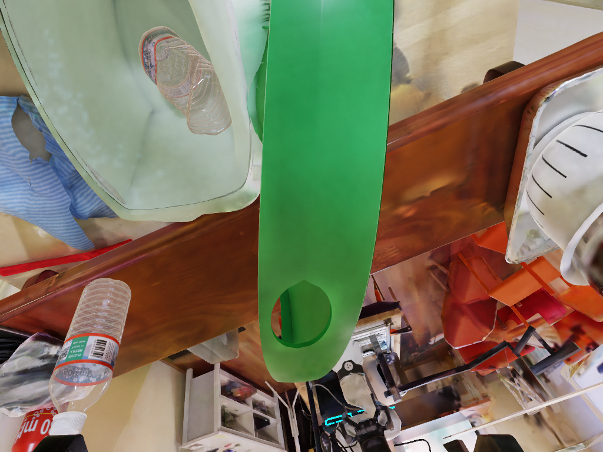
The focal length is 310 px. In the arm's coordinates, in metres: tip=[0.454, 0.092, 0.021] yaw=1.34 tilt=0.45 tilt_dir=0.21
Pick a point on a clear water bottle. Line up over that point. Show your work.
Clear water bottle: at (96, 310)
Spot straight below the gripper: (269, 308)
Error right in the image ≈ -0.225 m
Error up in the image ≈ -0.274 m
Image right, in the arm's axes = (cos(yaw), sin(yaw)) = (cos(1.34), sin(1.34)) = (0.229, 0.973)
Image up, in the arm's axes = (-sin(yaw), cos(yaw)) = (-0.973, 0.229)
Move = error right × image right + error up × image up = -0.225 × (0.229, 0.973) + (-0.274) × (-0.973, 0.229) = (0.215, -0.282) m
Target = tip + move = (0.454, 0.092) + (0.215, -0.282) = (0.669, -0.190) m
Length of the move = √(0.215² + (-0.282)²) = 0.355 m
Already lined up (within 0.02 m)? 0.355 ≥ 0.02, so no
